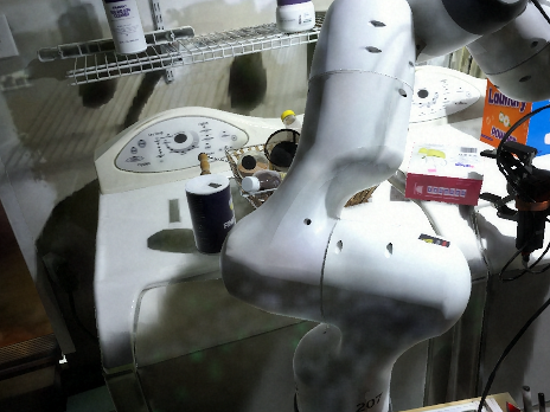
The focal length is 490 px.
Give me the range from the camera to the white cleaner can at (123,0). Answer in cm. 121.2 centimeters
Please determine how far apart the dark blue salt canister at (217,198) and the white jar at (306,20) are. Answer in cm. 62.0 centimeters
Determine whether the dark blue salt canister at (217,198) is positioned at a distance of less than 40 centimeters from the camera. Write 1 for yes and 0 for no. 0
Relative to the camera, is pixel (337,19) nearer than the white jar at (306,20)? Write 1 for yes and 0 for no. 1
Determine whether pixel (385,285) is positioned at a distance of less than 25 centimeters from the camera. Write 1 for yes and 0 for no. 0
